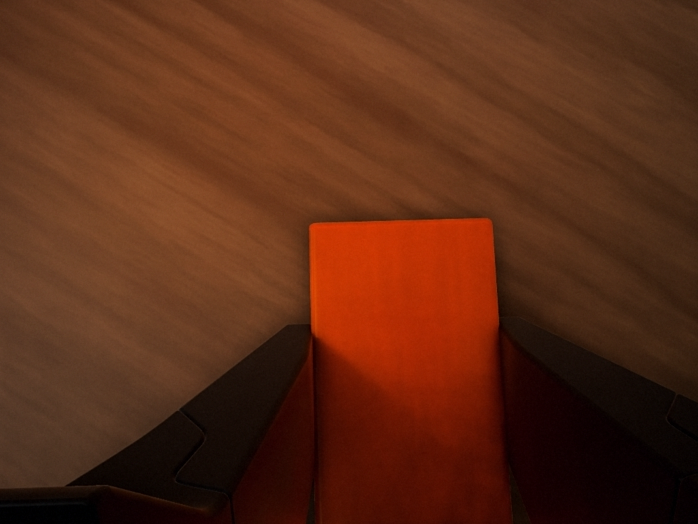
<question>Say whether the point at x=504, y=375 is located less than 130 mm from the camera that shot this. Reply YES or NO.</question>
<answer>YES.</answer>
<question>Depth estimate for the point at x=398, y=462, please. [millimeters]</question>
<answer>99</answer>
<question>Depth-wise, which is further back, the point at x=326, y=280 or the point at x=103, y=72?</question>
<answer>point at x=103, y=72</answer>
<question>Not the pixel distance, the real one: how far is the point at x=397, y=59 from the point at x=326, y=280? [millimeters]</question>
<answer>54</answer>
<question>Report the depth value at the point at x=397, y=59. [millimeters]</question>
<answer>136</answer>
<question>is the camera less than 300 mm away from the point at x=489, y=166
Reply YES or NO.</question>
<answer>YES.</answer>
